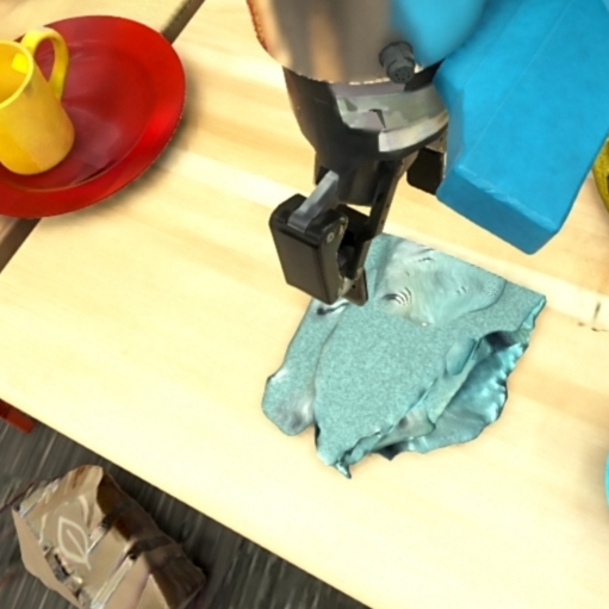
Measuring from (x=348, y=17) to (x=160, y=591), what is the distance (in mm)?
1247

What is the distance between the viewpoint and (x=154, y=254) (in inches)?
24.98

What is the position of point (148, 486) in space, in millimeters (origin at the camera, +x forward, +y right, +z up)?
(1517, -344, -402)

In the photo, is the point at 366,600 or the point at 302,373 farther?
the point at 302,373

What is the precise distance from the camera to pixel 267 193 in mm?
643

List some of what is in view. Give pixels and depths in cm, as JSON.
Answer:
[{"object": "yellow mug", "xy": [19, 131], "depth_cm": 63.3}, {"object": "brown bag", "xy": [103, 565], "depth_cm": 129.7}, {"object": "light blue cloth", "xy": [446, 356], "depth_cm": 53.3}]

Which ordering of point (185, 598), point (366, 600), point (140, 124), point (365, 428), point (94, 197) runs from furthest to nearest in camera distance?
1. point (185, 598)
2. point (140, 124)
3. point (94, 197)
4. point (365, 428)
5. point (366, 600)

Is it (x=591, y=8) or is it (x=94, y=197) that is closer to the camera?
(x=591, y=8)

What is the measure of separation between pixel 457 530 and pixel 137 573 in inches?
37.57

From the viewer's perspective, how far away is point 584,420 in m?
0.509

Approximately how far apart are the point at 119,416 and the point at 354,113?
394 millimetres

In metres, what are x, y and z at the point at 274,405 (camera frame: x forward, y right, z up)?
(0.546, -0.024, -0.081)

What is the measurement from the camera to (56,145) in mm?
674

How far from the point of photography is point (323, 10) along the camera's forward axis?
0.209m

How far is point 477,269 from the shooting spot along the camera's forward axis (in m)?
0.558

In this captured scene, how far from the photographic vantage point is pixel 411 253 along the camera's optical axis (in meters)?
0.573

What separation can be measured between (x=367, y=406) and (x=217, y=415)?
0.124 m

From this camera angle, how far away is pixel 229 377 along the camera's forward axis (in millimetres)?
570
